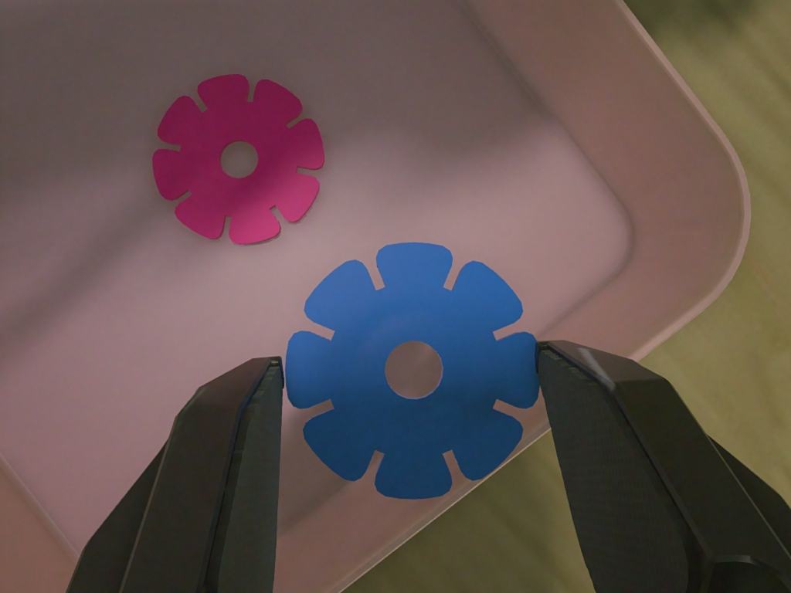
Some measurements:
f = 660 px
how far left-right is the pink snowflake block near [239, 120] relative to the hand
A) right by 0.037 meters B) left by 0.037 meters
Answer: B
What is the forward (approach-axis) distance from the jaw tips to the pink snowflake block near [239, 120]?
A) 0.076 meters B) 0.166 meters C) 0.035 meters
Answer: A
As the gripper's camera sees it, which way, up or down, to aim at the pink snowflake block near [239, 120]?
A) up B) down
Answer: A
